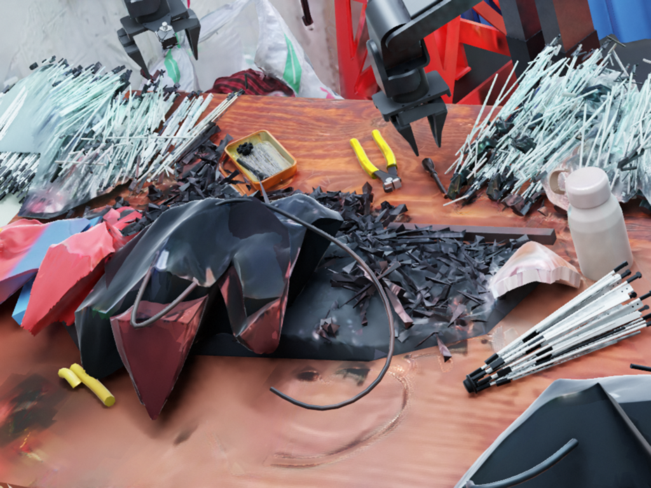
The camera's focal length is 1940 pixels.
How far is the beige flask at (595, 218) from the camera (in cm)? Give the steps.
Real size ≈ 7.1 cm
Edge pixels: (569, 228), (621, 209)
Size in the image = √((621 − 569)² + (228 − 209)²) = 55 px
Depth = focal length × real size ÷ size in the image = 1940 × 7.1 ÷ 55 = 250.4 cm
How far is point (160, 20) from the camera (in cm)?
306.5
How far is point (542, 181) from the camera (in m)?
2.666
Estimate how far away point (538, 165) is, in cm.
273.4
